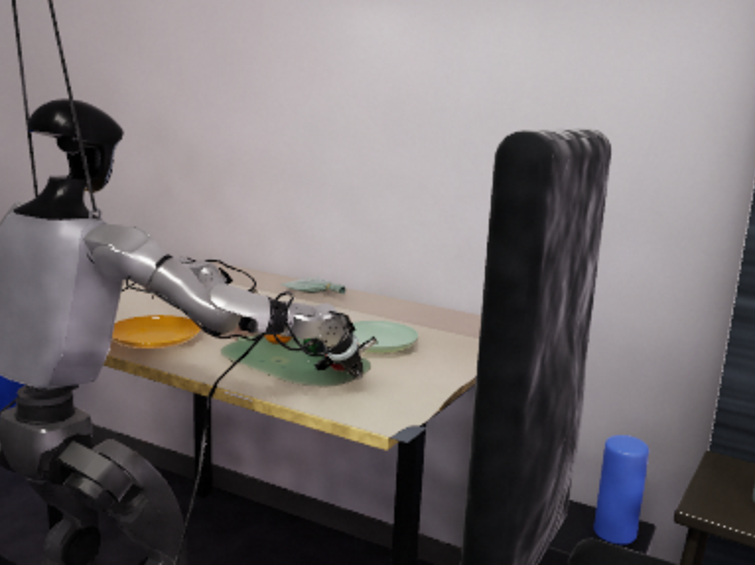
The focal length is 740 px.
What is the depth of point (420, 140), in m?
1.97
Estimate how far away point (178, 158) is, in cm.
233.7
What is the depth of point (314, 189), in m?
2.15
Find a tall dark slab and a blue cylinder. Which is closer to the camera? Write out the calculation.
Tall dark slab: pixel (560, 252), depth: about 112.5 cm
Blue cylinder: pixel (617, 449), depth: about 171.4 cm
Compare the depths: 112.5 < 171.4
Closer to the camera: tall dark slab
